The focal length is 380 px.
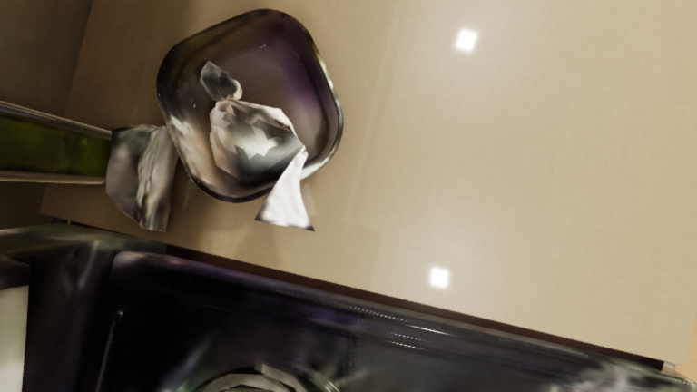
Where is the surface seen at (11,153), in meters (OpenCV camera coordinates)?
(-0.216, -0.027, 0.245)

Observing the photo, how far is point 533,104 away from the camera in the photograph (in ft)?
1.213

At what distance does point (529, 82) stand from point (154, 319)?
421 mm

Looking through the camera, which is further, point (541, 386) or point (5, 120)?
point (541, 386)

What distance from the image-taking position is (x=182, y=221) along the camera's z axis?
1.171ft

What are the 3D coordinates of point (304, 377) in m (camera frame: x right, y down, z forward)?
(-0.041, 0.170, 0.361)

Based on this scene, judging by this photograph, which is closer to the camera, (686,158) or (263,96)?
(263,96)

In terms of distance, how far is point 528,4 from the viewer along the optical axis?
36.9 centimetres

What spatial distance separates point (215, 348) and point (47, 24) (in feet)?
1.017

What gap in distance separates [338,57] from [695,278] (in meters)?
0.408

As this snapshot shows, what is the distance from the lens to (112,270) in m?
0.352

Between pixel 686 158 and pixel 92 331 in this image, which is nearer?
pixel 92 331

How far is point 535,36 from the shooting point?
0.370 metres

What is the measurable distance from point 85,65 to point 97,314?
228 millimetres

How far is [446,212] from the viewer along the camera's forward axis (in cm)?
36.6

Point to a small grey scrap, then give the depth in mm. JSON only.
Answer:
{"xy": [216, 83], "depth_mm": 299}

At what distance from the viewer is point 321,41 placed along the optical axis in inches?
14.24

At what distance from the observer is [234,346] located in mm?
362
